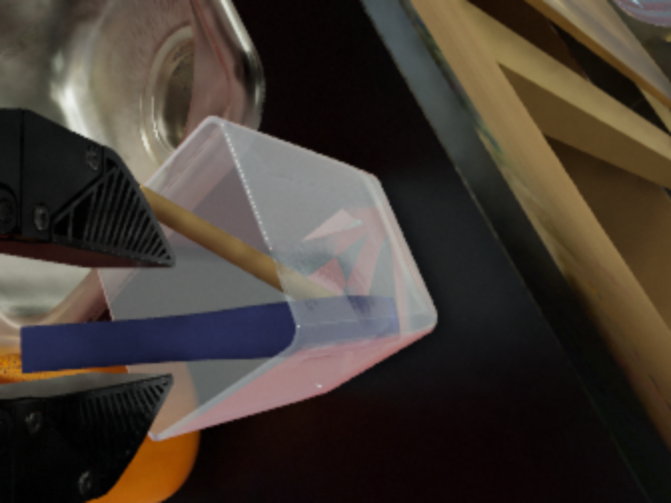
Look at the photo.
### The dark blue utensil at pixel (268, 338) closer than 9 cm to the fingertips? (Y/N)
Y

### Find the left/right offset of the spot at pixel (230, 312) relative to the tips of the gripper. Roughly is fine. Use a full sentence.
The lateral shift required before the jaws line up with the spot at pixel (230, 312) is 2 cm to the right.

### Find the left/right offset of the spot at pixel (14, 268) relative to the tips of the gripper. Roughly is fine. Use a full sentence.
Taken left-right from the claw, the spot at pixel (14, 268) is located 22 cm to the left.

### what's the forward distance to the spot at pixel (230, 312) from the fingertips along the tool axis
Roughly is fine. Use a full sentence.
In the gripper's forward direction, the gap from the tips to the spot at pixel (230, 312) measures 4 cm.

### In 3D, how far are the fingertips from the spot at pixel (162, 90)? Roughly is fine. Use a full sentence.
The distance from the fingertips to the spot at pixel (162, 90) is 43 cm.

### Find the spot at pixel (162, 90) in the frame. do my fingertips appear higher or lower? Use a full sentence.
The fingertips are lower in the frame.

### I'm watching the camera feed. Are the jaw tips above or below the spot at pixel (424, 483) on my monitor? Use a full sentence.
In the picture, the jaw tips are above the spot at pixel (424, 483).

